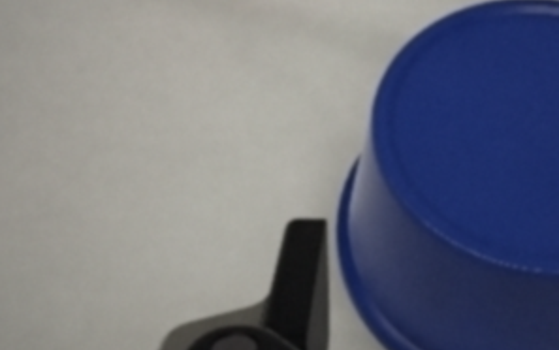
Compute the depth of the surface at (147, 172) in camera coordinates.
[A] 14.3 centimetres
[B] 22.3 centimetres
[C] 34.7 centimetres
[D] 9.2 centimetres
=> [B] 22.3 centimetres
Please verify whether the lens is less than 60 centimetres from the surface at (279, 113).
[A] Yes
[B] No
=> [A] Yes
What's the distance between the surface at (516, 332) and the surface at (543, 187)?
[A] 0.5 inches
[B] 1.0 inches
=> [B] 1.0 inches
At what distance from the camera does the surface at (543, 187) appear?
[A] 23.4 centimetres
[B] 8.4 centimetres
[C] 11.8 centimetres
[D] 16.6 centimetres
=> [D] 16.6 centimetres
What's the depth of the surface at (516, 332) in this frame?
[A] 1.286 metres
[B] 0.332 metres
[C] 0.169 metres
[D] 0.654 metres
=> [C] 0.169 metres
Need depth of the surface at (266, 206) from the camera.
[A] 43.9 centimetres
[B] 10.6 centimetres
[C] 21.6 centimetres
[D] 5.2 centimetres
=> [C] 21.6 centimetres
